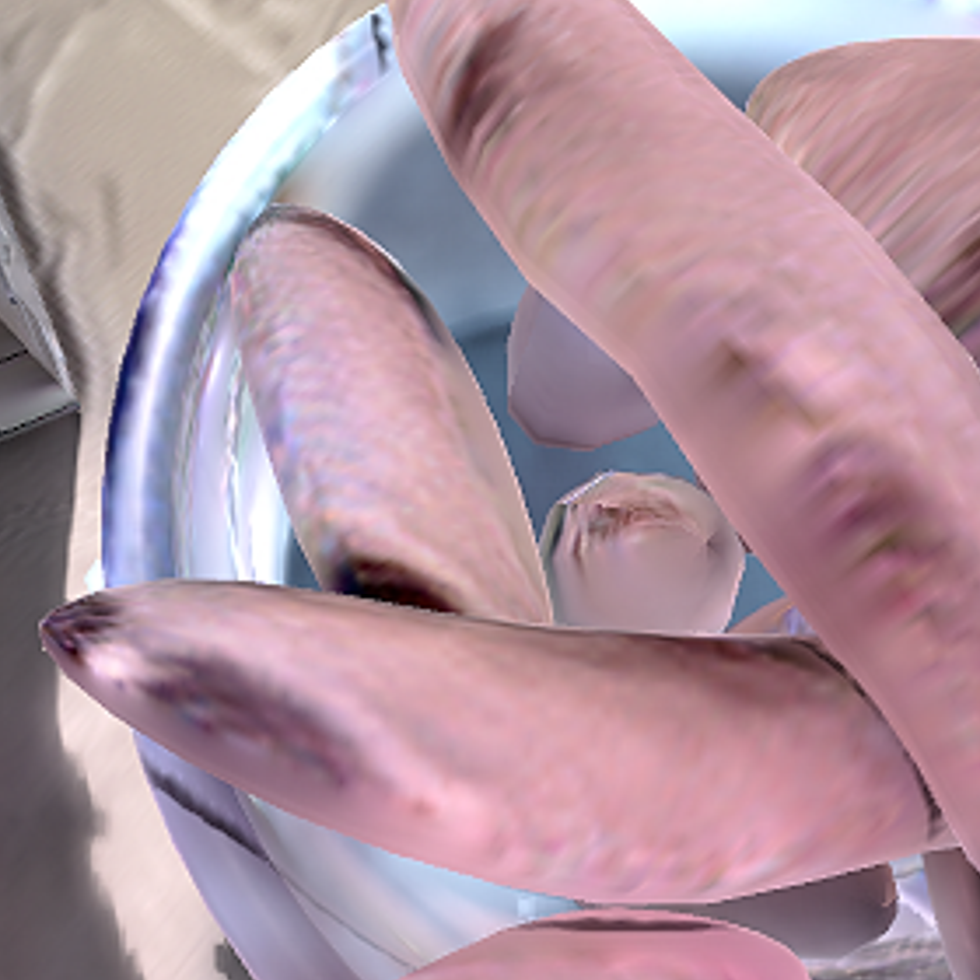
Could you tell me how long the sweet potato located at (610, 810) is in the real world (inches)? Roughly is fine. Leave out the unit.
4
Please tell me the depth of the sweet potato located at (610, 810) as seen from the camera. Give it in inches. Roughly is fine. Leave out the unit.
5
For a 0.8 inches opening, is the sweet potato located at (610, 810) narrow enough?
No.
